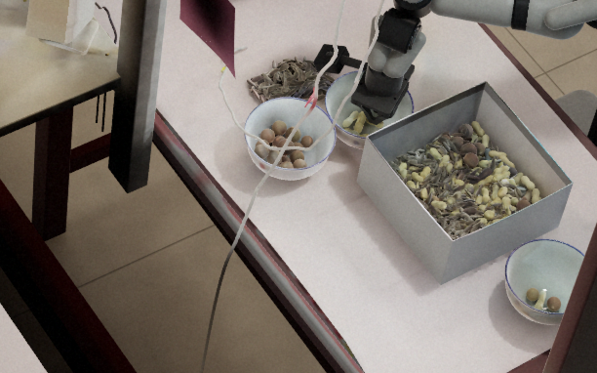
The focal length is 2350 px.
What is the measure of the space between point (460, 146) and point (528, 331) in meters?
0.330

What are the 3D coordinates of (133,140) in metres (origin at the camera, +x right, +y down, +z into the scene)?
(-0.254, -0.071, 3.606)

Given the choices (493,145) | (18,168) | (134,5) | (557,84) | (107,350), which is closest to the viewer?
(134,5)

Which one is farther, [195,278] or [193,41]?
[195,278]

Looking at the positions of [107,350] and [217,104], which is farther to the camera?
[107,350]

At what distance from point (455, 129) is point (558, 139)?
0.560 feet

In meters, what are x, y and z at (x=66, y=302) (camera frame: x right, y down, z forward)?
(-0.414, 0.207, 4.204)

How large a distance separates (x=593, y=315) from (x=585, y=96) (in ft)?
5.780

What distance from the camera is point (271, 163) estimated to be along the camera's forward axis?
3.567 metres

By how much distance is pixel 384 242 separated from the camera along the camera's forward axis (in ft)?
11.610

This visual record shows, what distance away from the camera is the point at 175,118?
3638 mm

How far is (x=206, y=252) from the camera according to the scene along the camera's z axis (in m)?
4.430

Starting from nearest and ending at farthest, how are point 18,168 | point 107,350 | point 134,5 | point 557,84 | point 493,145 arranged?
point 134,5 < point 493,145 < point 107,350 < point 18,168 < point 557,84

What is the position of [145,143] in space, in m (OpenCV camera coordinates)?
(-0.236, -0.067, 3.633)

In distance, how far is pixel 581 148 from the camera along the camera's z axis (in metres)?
3.695

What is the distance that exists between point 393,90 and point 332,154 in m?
0.156

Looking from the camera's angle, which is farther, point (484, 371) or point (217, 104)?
point (217, 104)

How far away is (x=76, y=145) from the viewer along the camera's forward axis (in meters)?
4.550

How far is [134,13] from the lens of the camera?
340.6 cm

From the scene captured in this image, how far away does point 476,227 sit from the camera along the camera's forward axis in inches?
139.13

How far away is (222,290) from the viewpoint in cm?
438.1

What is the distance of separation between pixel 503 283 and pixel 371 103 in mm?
336

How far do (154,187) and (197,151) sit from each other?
915 mm
